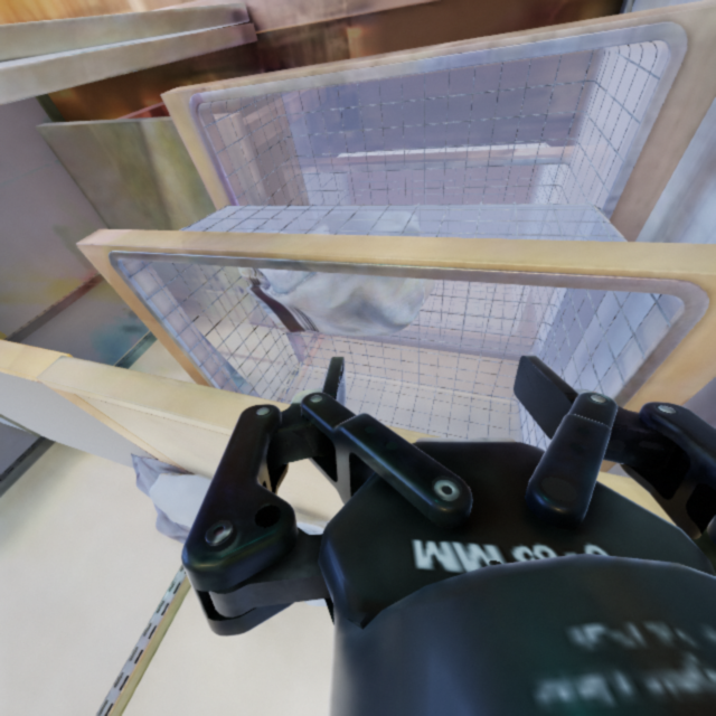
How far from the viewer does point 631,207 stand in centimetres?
35.0

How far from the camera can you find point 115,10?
3.089 ft

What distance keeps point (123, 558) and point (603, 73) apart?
3.666ft

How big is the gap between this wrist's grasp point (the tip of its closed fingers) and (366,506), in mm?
106

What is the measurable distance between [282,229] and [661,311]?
345mm

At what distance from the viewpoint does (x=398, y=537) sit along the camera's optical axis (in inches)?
2.72

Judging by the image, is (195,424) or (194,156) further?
(194,156)

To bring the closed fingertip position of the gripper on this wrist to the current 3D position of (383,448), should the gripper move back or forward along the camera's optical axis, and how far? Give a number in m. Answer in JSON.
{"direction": "back", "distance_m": 0.086}

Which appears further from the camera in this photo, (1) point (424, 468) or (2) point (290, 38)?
(2) point (290, 38)

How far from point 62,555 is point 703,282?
1.06 metres

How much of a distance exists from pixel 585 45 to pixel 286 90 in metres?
0.30

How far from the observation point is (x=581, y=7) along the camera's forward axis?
67.5cm

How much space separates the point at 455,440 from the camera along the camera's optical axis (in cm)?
9.9

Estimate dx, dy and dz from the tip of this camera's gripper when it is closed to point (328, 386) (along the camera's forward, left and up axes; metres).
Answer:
(-0.043, 0.049, -0.009)

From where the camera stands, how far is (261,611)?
0.242 ft

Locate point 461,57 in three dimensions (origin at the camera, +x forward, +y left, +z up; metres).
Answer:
(0.301, -0.099, 0.287)

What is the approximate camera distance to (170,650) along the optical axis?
539 mm

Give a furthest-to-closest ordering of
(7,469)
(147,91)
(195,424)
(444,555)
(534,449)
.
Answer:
(147,91) → (7,469) → (195,424) → (534,449) → (444,555)

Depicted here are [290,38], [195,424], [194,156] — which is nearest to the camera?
[195,424]

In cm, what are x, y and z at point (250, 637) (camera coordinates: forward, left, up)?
(53.7, 18.4, -47.6)

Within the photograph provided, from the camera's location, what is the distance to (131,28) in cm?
58.6

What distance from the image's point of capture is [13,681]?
1.764 ft

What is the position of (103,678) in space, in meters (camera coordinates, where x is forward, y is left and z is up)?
(0.526, 0.425, -0.536)

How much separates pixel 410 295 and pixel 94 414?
1.390ft

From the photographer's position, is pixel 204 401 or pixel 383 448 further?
pixel 204 401

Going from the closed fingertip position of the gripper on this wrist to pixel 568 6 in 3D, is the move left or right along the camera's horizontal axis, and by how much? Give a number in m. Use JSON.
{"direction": "right", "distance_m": 0.418}

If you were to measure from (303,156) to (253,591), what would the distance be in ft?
2.25
